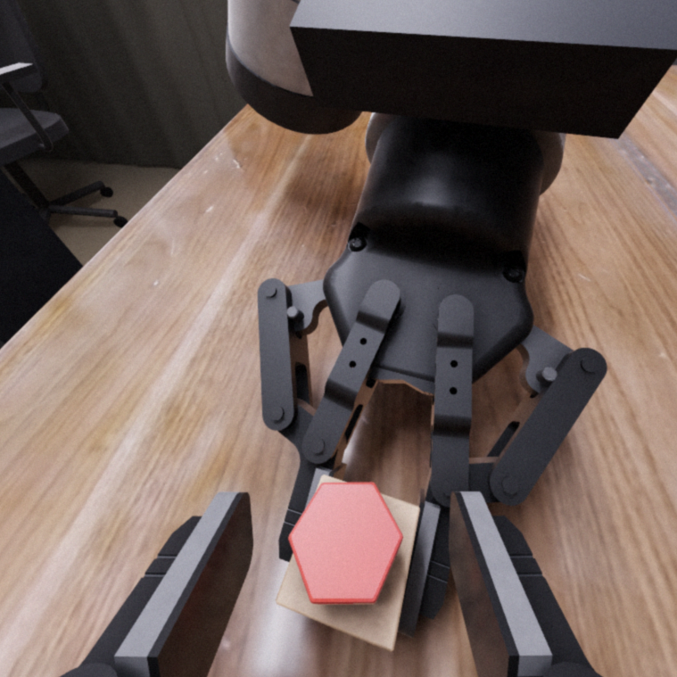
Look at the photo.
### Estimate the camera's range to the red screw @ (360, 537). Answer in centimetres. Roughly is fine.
8 centimeters

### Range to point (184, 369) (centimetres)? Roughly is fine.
21 centimeters

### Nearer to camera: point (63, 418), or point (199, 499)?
point (199, 499)

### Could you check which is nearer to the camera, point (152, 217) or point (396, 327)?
point (396, 327)

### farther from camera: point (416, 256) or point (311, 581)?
point (416, 256)

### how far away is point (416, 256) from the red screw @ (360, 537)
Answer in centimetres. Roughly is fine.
10 centimeters

